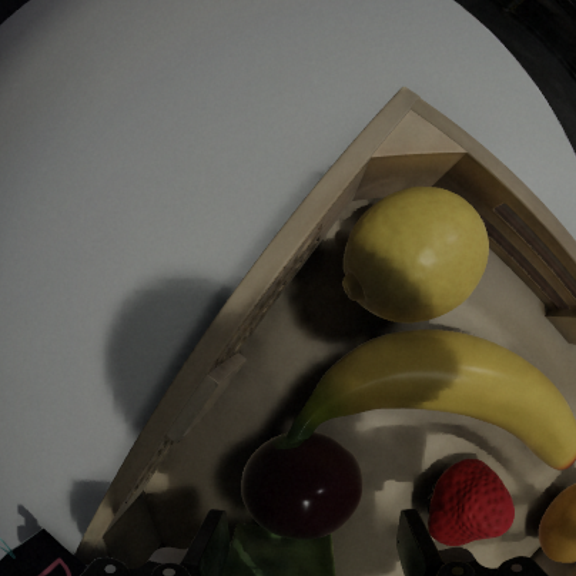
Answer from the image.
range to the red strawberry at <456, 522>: 10.0 cm
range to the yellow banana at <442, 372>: 10.6 cm
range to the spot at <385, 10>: 15.8 cm
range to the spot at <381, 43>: 15.6 cm
